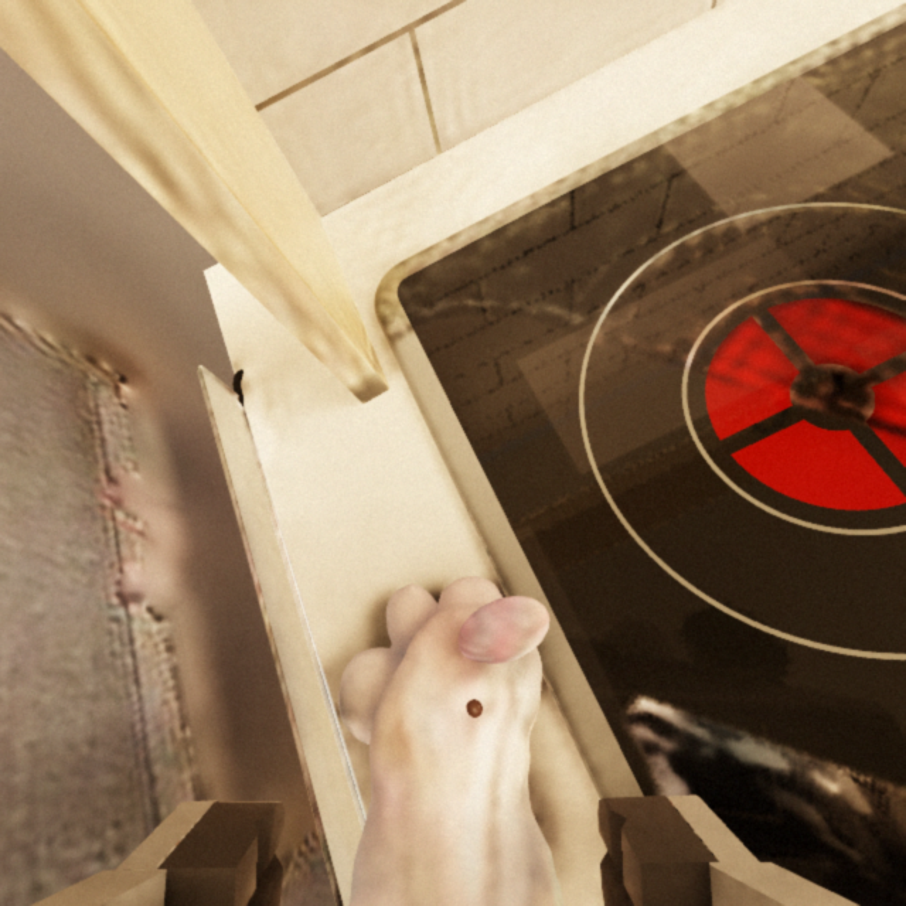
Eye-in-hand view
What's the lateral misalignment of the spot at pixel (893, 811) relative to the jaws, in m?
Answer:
For the spot at pixel (893, 811): 0.078 m to the right.
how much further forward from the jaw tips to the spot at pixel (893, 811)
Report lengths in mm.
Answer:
Close to 8 mm.
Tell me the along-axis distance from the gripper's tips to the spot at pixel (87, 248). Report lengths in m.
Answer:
About 0.243 m, forward only.
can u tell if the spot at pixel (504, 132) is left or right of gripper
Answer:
That's right.
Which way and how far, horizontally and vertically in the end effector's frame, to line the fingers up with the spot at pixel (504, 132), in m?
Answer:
The alignment correction needed for the spot at pixel (504, 132) in the tool frame is 0.019 m to the right and 0.177 m up.
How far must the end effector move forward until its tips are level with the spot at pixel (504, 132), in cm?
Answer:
Roughly 5.6 cm ahead of the tips.
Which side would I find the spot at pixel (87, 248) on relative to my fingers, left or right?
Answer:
My answer: left.
